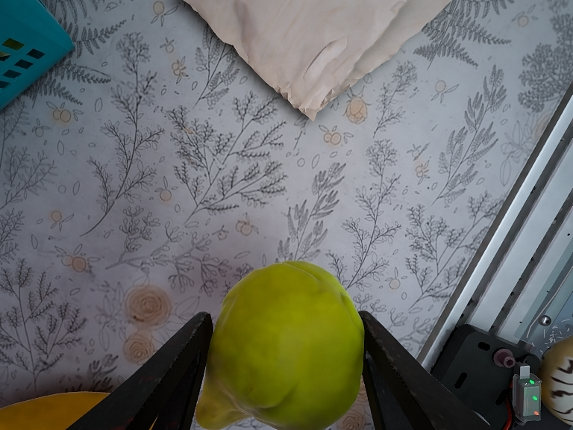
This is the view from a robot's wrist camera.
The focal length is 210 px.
**How far apart, point to point, are the green fake fruit located at x=274, y=320 and point x=327, y=169? Use a full sentence.**
In the real scene, the green fake fruit located at x=274, y=320 and point x=327, y=169 are separated by 13.0 centimeters, point to point.

**What is the range offset of point x=327, y=169 behind the green fake fruit located at x=274, y=320? Use a full sentence.**
Behind the green fake fruit located at x=274, y=320, at a greater camera distance, sits point x=327, y=169, by 10.5 centimeters.

**Measure the straight-line distance from point x=224, y=319 to point x=548, y=100. Use a full sentence.**
Taking depth into account, point x=224, y=319 and point x=548, y=100 are 27.2 centimeters apart.

**At what distance from the camera does point x=177, y=80 appear? Use a full sentence.**
In this image, the depth of point x=177, y=80 is roughly 15.9 centimeters.

**Tell me how far into the scene point x=248, y=207 sits, measured from the camera. Use a full sentence.**
Relative to the camera, point x=248, y=207 sits at a depth of 17.0 centimeters.

**checking depth order, point x=548, y=100 or point x=224, y=319 nearer the camera? Use a full sentence.**
Of point x=224, y=319 and point x=548, y=100, the one nearer the lens is point x=224, y=319.

**Point x=336, y=8 — depth? Use a full sentence.**
In this image, the depth of point x=336, y=8 is roughly 13.6 centimeters.

